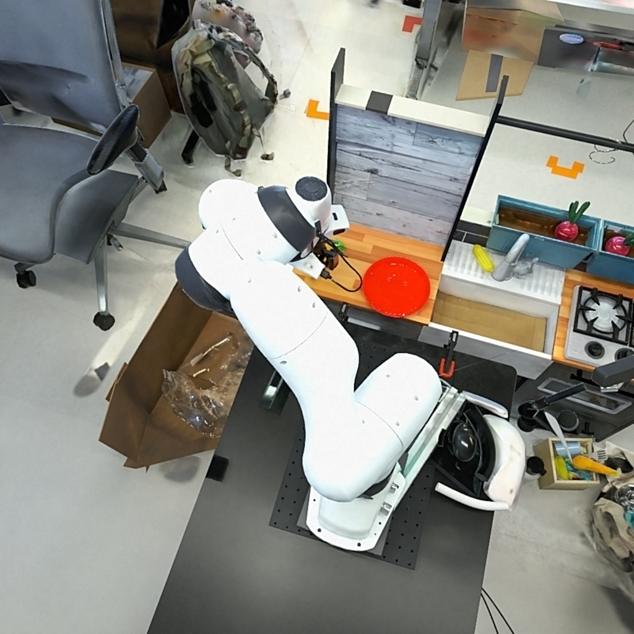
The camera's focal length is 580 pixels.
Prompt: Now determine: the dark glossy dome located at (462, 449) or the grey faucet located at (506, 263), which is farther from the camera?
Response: grey faucet

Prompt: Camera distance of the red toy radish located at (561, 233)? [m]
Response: 1.47

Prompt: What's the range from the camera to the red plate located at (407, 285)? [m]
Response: 1.58

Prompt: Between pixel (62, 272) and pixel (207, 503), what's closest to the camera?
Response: pixel (207, 503)

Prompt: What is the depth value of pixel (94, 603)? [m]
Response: 1.77

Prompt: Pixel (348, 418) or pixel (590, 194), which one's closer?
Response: pixel (348, 418)

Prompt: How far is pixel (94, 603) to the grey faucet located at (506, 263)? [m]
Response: 1.56

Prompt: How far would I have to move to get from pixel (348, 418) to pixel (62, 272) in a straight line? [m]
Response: 1.84

